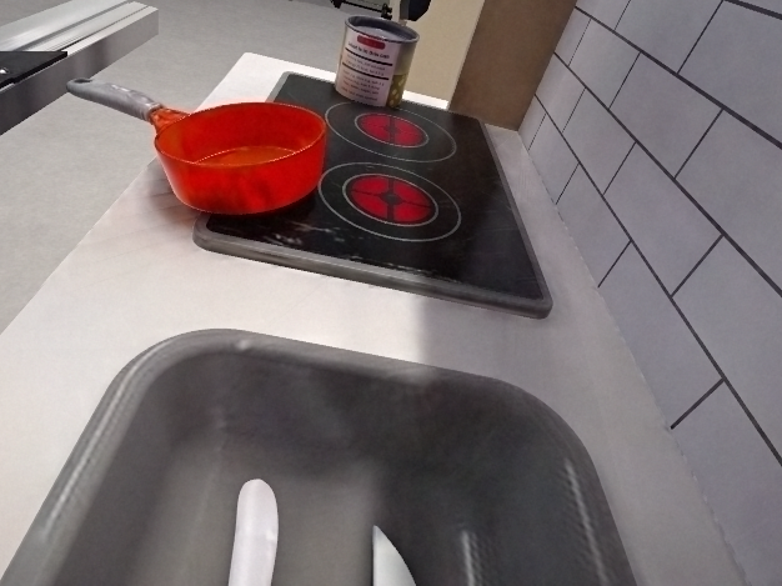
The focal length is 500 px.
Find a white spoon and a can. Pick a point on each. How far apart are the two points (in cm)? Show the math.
White spoon: at (262, 524), depth ≈ 19.1 cm
Can: at (365, 76), depth ≈ 41.4 cm
Offset across the image ≈ 26.8 cm
Depth offset = 41.4 - 19.1 = 22.3 cm
Distance = sqrt(offset across the image^2 + depth offset^2) = sqrt(26.8^2 + 22.3^2) = 34.9 cm
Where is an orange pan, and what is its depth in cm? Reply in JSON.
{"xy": [210, 153], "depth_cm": 30.0}
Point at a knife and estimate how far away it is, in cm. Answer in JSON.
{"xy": [386, 554], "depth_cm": 19.2}
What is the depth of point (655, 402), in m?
0.23
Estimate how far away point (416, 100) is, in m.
0.49
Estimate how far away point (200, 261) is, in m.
0.23
